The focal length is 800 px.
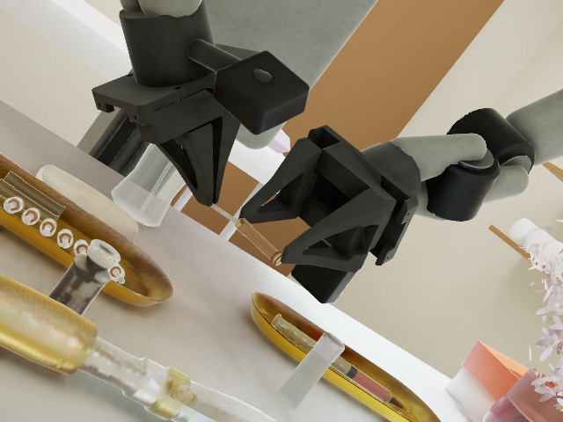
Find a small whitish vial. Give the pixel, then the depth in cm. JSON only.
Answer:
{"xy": [293, 382], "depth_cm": 52.9}

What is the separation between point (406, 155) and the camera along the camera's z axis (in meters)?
0.619

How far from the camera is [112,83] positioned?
53.3 cm

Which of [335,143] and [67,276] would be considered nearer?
[67,276]

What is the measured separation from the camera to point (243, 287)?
0.707 meters

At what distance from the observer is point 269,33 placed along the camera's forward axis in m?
0.841

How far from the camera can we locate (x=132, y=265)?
1.824 ft

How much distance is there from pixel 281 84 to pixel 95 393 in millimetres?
201

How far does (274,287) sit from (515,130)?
27.1cm

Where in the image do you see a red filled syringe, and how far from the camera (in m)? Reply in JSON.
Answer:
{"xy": [371, 384], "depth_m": 0.668}

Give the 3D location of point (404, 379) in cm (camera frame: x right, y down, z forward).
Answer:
(12.5, 17.1, 80.8)

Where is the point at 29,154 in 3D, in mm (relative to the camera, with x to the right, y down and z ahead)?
(-199, -45, 628)

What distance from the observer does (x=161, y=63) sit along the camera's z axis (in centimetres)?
50.2

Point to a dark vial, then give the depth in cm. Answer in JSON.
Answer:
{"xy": [76, 281], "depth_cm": 40.4}

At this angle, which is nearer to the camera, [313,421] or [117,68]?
[313,421]

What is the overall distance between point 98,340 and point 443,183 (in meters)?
0.351

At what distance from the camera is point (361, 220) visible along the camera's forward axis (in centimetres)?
55.1

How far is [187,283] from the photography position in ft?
2.011

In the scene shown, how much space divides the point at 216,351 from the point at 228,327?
57 mm

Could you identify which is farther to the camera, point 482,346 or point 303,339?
point 482,346
